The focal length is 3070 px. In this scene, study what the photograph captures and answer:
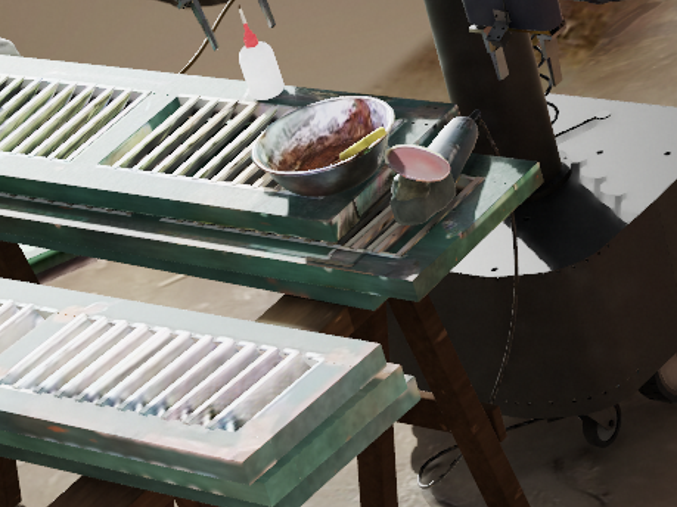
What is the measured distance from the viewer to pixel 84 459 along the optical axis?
4.164m

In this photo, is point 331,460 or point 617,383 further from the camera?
point 617,383

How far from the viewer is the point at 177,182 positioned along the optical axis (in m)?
4.661

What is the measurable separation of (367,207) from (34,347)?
535mm

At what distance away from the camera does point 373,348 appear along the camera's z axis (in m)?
4.066

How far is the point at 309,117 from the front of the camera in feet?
15.081

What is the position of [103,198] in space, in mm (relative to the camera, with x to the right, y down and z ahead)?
(-361, -85, 4720)

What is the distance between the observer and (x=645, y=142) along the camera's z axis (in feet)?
17.399

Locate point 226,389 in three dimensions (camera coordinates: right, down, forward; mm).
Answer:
(-149, 181, 4066)

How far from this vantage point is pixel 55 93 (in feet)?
16.755

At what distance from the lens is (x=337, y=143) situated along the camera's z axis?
459.6 centimetres

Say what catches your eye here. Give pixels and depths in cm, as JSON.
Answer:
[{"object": "green slatted panel", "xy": [487, 186], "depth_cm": 447.3}, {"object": "white squeeze glue bottle", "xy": [261, 68], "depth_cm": 477.7}, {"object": "angle grinder", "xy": [446, 158], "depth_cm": 446.7}]

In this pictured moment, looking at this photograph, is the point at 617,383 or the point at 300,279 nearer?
the point at 300,279

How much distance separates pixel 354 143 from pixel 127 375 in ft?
1.934

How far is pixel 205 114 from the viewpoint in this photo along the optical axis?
4.842 m

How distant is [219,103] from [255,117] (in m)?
0.074

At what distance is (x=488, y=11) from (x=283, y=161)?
1.297 ft
